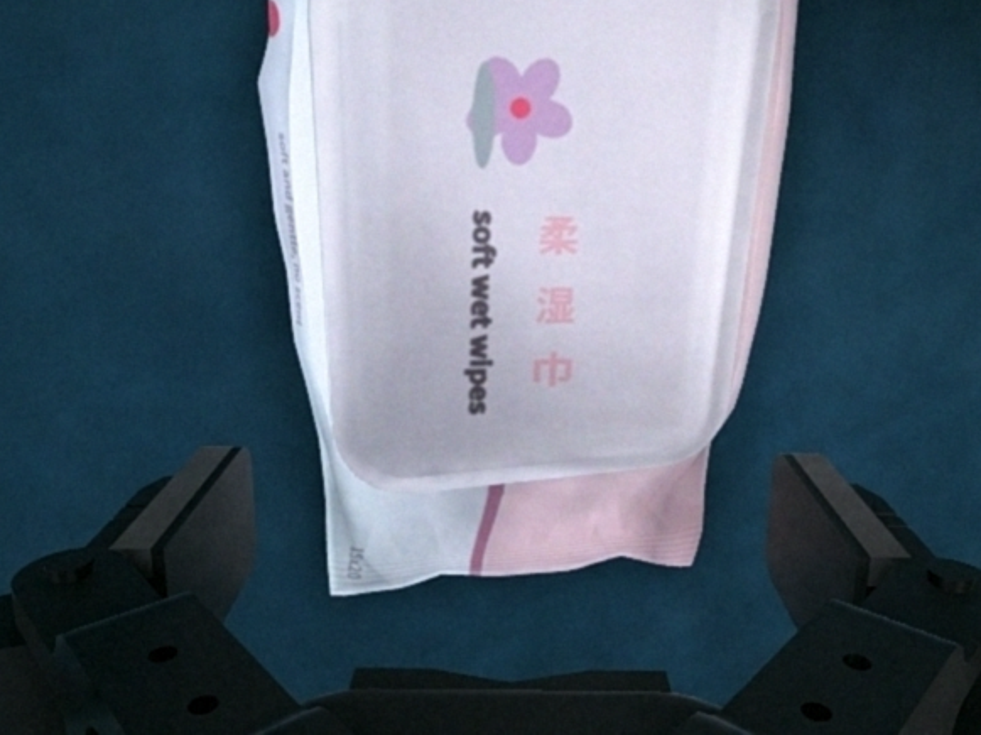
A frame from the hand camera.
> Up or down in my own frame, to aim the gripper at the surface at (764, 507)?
To aim directly at the surface at (764, 507), the end effector must shift, in its own frame, down.
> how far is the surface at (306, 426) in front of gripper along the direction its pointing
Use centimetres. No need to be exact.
Measured along the approach axis, the fingertips are short of the surface at (306, 426) by 5 cm.
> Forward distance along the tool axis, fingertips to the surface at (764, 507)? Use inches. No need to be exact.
Along where the gripper points, the separation between its tips and the surface at (764, 507) is 3 in.
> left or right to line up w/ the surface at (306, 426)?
With the gripper as reference, the surface at (306, 426) sits to the left.
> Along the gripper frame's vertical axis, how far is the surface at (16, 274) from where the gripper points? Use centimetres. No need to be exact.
The up/down move of the end effector in its own frame that lines it up with the surface at (16, 274) is 3 cm up.
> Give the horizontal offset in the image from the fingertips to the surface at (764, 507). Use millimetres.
For the fingers to line up with the surface at (764, 507), the hand should shift 65 mm to the right.
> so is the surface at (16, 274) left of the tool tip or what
Yes
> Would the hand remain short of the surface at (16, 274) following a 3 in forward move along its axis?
No
